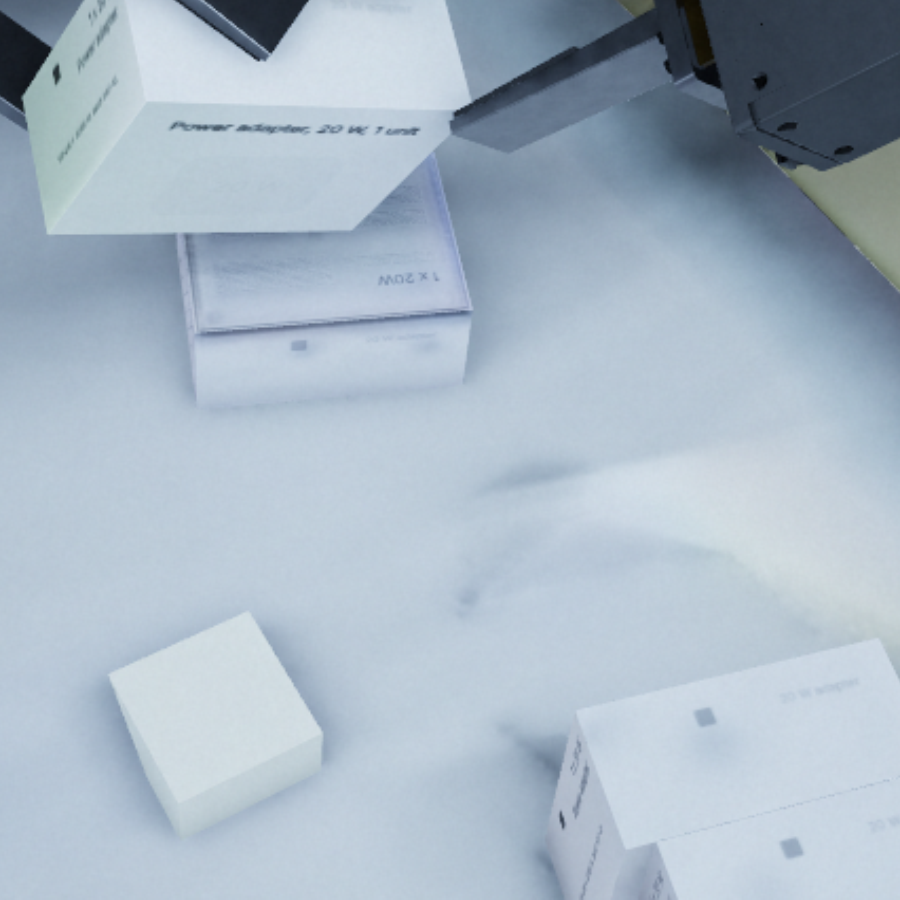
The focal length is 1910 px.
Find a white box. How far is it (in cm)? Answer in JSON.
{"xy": [132, 115], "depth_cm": 48.9}
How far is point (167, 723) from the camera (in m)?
0.59
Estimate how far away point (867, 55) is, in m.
0.44
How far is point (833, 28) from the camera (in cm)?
44.3
